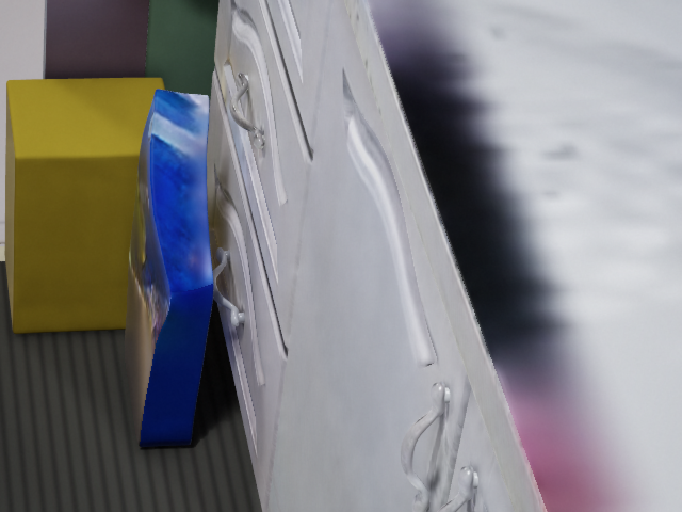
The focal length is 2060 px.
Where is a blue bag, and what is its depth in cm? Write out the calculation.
Location: (161, 205)
Edges: (162, 445), (180, 93)
Size in pixels = √((180 − 162)² + (445 − 93)²) = 352 px
True size ≈ 37.4 cm
Distance = focal length × true size ÷ size in pixels = 2060 × 37.4 ÷ 352 = 218.9 cm
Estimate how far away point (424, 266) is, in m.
1.369
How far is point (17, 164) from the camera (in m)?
2.117
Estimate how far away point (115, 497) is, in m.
2.097
